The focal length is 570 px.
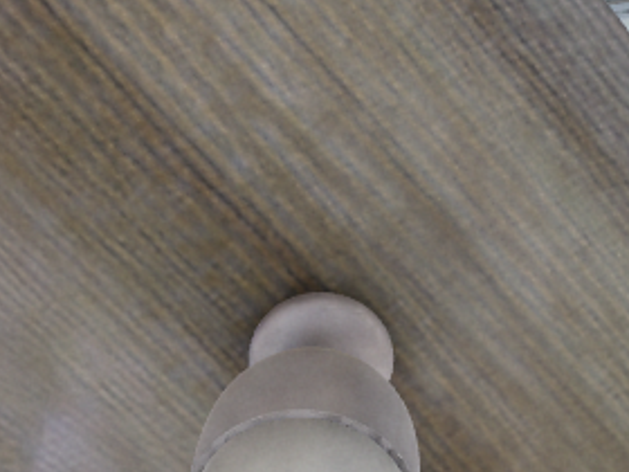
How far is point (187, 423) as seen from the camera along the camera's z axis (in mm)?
188

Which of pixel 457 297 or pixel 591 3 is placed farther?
pixel 457 297

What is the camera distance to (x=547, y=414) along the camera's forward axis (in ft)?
0.58

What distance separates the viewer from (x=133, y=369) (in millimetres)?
183

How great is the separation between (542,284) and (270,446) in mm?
95

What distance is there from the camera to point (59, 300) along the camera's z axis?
17.7 cm

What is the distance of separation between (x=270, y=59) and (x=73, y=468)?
5.66 inches

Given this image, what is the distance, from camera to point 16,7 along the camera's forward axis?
0.15 metres

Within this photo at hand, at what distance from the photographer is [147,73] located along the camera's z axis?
15.2cm

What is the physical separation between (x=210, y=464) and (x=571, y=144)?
0.386 ft

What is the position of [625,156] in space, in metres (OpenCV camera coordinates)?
(0.087, -0.022, 0.148)

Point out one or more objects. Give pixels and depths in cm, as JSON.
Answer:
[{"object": "wooden egg cup", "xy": [299, 358], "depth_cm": 12.8}]

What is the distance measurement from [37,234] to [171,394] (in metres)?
0.06

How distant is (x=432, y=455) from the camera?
0.18 m

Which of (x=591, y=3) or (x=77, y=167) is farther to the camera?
(x=77, y=167)

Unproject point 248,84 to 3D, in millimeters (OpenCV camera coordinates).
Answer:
(-17, -41, 150)

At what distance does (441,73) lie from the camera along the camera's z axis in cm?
14.5
